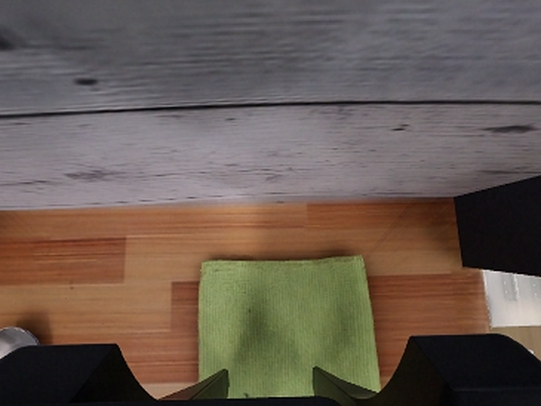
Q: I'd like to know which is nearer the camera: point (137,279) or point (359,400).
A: Closer: point (359,400)
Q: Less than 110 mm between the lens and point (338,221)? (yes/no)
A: no
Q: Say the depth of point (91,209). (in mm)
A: Depth: 173 mm.
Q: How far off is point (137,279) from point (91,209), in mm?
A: Somewhere around 57 mm.
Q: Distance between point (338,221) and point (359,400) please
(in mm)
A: approx 109 mm
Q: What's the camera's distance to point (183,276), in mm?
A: About 165 mm from the camera.
